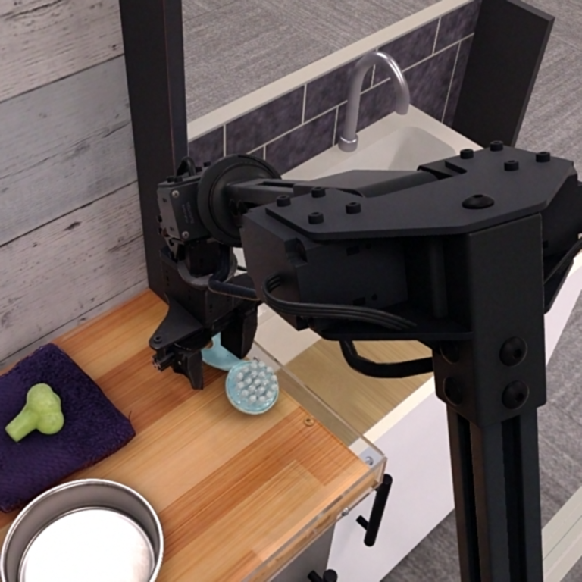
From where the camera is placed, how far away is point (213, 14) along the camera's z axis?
86.32 inches

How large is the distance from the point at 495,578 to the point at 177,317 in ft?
1.17

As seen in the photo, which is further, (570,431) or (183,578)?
(570,431)

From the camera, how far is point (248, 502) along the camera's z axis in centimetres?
57.4

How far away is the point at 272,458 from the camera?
0.60m

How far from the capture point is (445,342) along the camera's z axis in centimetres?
23.8

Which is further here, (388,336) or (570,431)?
(570,431)

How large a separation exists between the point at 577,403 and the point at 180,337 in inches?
39.64

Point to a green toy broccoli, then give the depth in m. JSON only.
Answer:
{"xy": [48, 402], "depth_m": 0.579}

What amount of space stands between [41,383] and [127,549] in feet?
0.49

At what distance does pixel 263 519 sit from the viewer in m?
0.57

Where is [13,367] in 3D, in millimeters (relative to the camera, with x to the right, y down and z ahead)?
(-214, 59, 641)

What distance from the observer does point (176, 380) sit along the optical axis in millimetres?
641

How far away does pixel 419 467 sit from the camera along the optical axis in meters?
0.93

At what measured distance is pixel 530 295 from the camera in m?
0.23

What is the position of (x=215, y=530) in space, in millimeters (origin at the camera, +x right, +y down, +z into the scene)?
(-51, 161, 559)

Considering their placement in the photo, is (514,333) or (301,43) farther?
(301,43)

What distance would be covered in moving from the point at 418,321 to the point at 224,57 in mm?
1919
